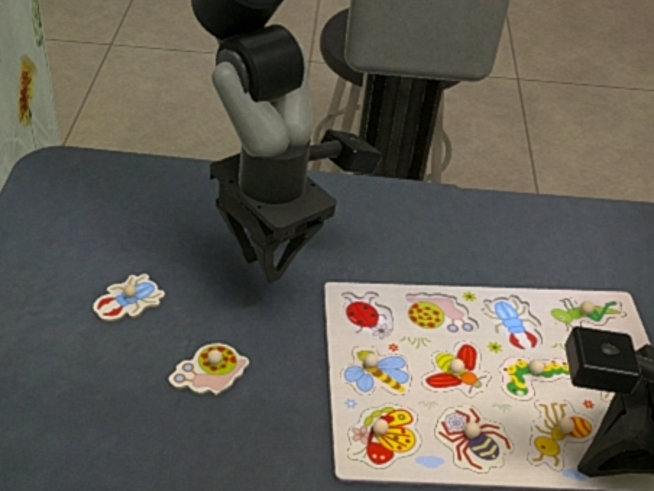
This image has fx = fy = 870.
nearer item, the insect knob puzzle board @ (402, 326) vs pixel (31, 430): pixel (31, 430)
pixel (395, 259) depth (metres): 0.903
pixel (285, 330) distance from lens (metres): 0.818
